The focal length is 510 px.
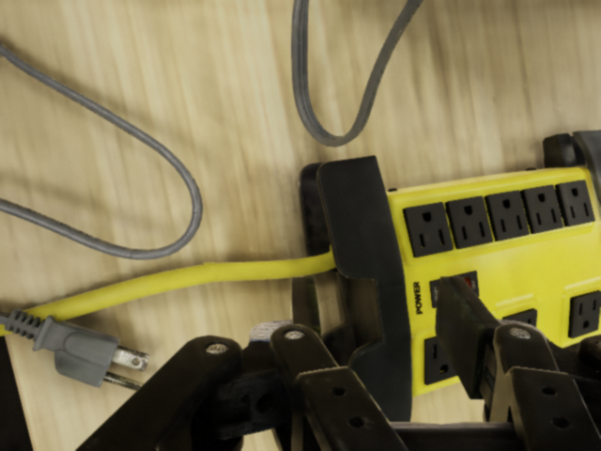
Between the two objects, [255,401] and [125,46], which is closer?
[255,401]

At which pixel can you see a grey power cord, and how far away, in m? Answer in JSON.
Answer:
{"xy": [70, 235], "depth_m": 0.212}

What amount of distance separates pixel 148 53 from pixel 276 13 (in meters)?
0.078

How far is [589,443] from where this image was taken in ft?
0.270

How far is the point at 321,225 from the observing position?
298mm

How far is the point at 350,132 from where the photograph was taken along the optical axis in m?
0.243

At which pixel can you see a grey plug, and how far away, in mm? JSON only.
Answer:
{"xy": [91, 364], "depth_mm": 237}

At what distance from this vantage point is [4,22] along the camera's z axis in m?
0.242

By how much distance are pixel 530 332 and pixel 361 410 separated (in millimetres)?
59

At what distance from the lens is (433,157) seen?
0.337 metres

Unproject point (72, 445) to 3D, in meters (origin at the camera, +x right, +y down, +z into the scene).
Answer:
(-0.114, 0.111, 0.255)

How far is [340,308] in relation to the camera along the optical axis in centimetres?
31.2

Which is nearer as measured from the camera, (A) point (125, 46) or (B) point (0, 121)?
(B) point (0, 121)

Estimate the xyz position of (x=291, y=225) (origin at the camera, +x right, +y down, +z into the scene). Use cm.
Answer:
(-0.5, 0.0, 29.9)

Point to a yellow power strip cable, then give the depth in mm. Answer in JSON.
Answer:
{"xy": [239, 273], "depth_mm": 263}

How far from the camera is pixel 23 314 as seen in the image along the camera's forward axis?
0.767ft

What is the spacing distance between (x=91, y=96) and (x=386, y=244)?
16.9 cm

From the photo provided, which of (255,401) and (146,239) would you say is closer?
(255,401)

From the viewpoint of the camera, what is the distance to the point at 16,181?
0.244 meters

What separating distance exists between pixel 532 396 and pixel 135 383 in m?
0.204
